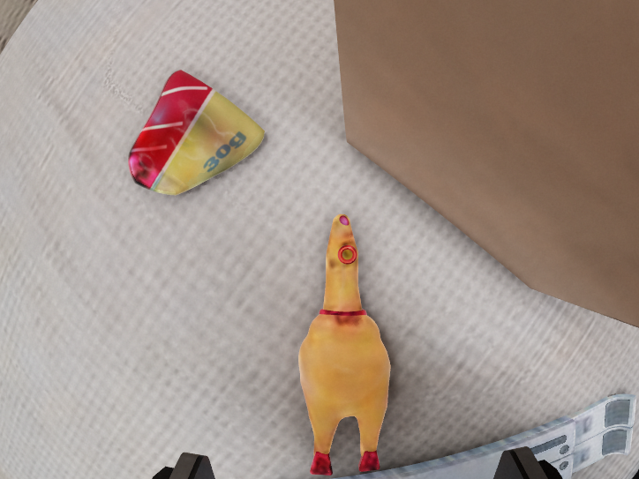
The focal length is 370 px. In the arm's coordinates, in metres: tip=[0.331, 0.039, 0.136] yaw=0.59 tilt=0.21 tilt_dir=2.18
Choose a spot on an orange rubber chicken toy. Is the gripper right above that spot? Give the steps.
Orange rubber chicken toy: pixel (359, 371)
Going straight down, the gripper lands at: (351, 374)
Error right in the image ≈ 0.005 m
Error up in the image ≈ 0.002 m
Image right, in the arm's axes = (cos(yaw), sin(yaw)) = (cos(0.59), sin(0.59)) = (0.831, 0.556)
Image up, in the arm's axes = (-sin(yaw), cos(yaw)) = (-0.556, 0.831)
Move = error right × image right + error up × image up = 0.005 × (0.831, 0.556) + 0.002 × (-0.556, 0.831) = (0.003, 0.004) m
Goal = tip + move = (0.331, 0.039) + (0.003, 0.004) = (0.334, 0.043) m
Length of the move = √(0.003² + 0.004²) = 0.005 m
Lined up (within 0.02 m)? 0.005 < 0.02, so yes
